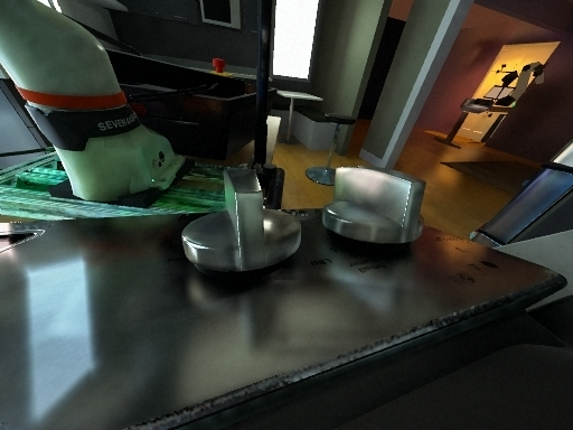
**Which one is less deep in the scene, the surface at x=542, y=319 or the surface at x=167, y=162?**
The surface at x=542, y=319.

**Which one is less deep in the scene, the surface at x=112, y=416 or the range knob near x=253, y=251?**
The surface at x=112, y=416.

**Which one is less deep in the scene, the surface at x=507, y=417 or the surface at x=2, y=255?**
The surface at x=507, y=417.

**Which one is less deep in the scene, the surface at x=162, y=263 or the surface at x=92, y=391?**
The surface at x=92, y=391.

